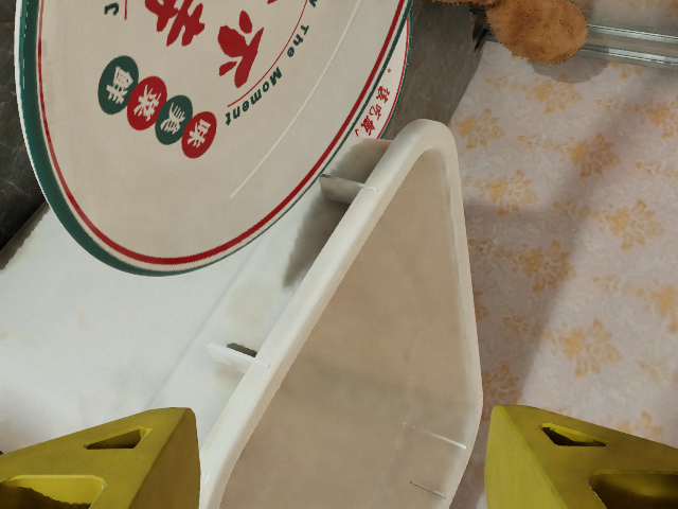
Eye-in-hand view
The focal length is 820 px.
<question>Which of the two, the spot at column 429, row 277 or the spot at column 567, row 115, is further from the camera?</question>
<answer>The spot at column 567, row 115.</answer>
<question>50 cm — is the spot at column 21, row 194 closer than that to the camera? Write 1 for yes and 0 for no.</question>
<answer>1</answer>
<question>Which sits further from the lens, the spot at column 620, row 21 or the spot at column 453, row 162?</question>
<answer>The spot at column 620, row 21.</answer>
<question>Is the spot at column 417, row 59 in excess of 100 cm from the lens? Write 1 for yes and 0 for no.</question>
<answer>0</answer>
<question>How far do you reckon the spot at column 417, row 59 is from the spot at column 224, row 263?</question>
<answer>49.3 cm.</answer>
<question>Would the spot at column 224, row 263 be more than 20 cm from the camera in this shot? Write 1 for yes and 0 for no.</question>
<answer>1</answer>
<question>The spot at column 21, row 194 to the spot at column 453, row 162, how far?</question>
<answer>21.3 cm.</answer>
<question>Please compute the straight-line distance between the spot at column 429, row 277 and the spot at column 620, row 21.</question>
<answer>56.3 cm.</answer>
